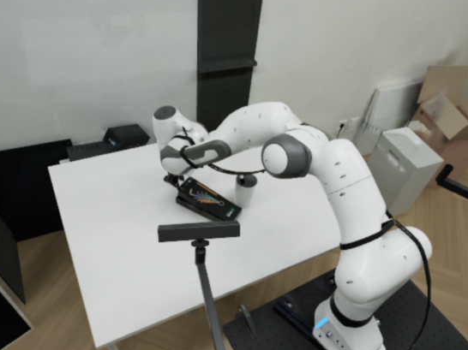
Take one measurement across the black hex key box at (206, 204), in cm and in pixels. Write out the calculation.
Actual span: about 10.8 cm
Edge pixels: (200, 215), (215, 191)
Span in pixels = sqrt((215 - 200)^2 + (215 - 191)^2) = 28 px
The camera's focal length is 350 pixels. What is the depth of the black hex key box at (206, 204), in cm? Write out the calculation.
Depth = focal length * actual span / span in pixels = 350 * 10.8 / 28 = 135.0 cm
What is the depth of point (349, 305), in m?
0.875
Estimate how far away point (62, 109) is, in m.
1.572
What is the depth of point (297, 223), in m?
1.390
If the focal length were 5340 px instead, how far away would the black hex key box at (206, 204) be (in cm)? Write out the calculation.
Depth = focal length * actual span / span in pixels = 5340 * 10.8 / 28 = 2059.7 cm
